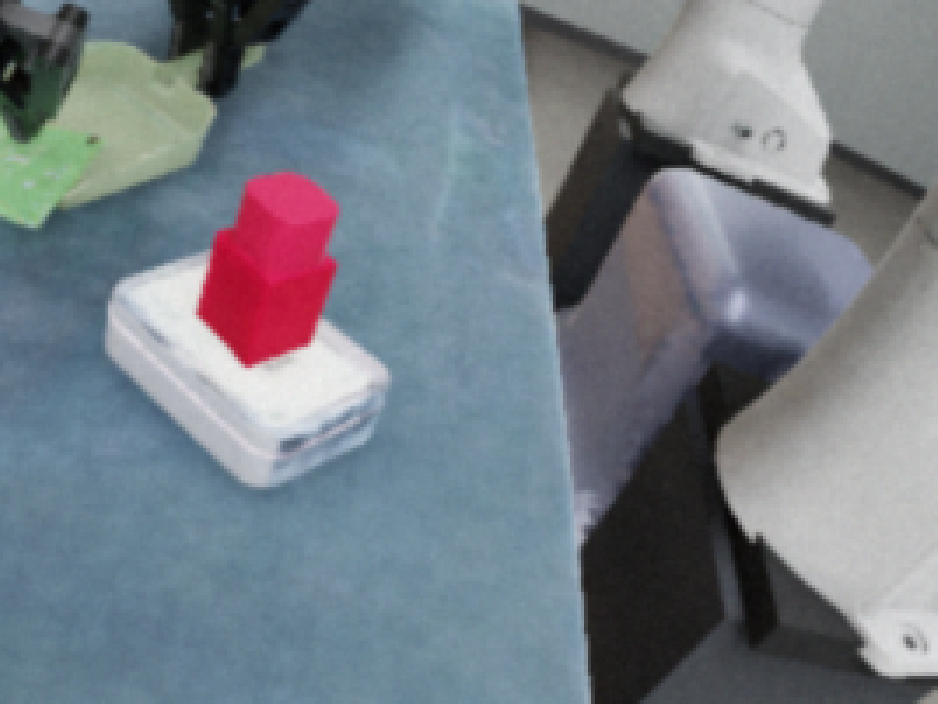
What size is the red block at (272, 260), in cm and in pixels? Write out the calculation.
Real span ≈ 6.6 cm
Endpoints: (240, 360), (301, 175)
Span in the image = √((301 − 240)² + (360 − 175)²) = 195 px
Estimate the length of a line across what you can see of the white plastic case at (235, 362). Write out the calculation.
Real span ≈ 10.5 cm
Endpoints: (126, 277), (349, 451)
Span in the image = √((349 − 126)² + (451 − 277)²) = 283 px
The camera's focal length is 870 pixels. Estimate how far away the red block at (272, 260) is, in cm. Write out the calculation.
Depth = focal length × real span / span in the image = 870 × 6.6 / 195 = 29.4 cm
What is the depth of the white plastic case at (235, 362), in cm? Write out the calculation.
Depth = focal length × real span / span in the image = 870 × 10.5 / 283 = 32.3 cm
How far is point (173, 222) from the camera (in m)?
0.396
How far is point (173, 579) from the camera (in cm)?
25.1
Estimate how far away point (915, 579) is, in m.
0.305
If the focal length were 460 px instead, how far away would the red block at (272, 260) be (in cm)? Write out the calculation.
Depth = focal length × real span / span in the image = 460 × 6.6 / 195 = 15.6 cm
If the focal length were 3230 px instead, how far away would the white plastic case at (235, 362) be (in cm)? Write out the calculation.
Depth = focal length × real span / span in the image = 3230 × 10.5 / 283 = 119.8 cm
